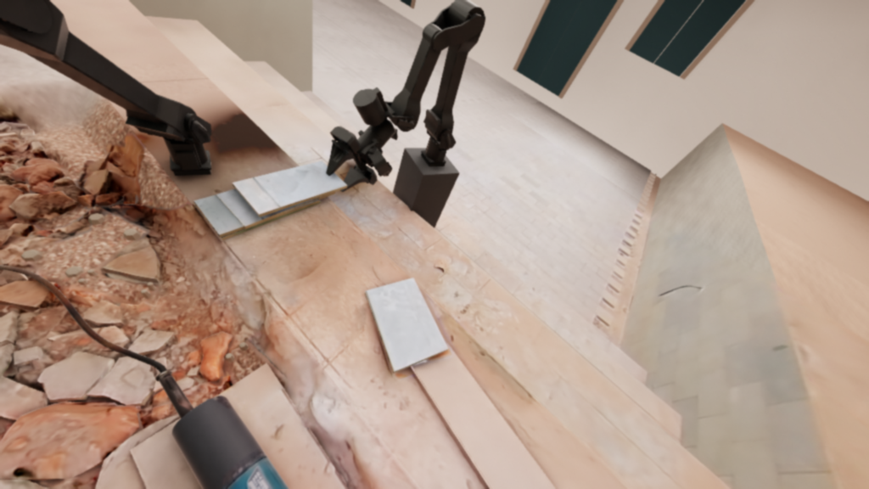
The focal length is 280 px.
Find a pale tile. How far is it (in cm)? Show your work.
Position in the image: (294, 181)
Edge pixels: (245, 200), (338, 176)
Apparent size = sqrt((338 - 245)^2 + (200 - 176)^2) = 96 px
Real size ≈ 19.7 cm
Depth = focal length * real size / apparent size = 280 * 19.7 / 96 = 57.5 cm
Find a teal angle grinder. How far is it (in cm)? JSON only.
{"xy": [203, 440], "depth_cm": 32.1}
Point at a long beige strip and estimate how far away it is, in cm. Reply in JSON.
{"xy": [497, 454], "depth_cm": 41.3}
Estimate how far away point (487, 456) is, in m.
0.407
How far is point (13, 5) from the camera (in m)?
0.243
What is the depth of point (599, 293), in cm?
197.6
